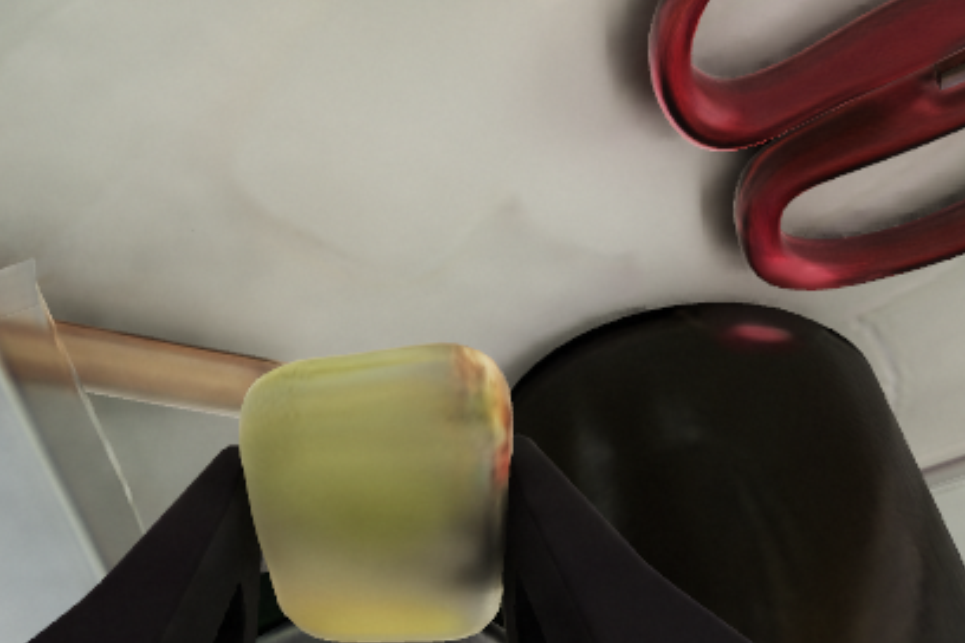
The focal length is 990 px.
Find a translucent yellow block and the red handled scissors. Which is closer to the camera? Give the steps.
Translucent yellow block: pixel (403, 542), depth ≈ 10.4 cm
Red handled scissors: pixel (862, 114), depth ≈ 14.6 cm
Compare the depths: 10.4 < 14.6
Closer to the camera: translucent yellow block
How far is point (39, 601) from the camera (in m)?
0.177
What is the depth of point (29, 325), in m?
0.155
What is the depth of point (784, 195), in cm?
15.4
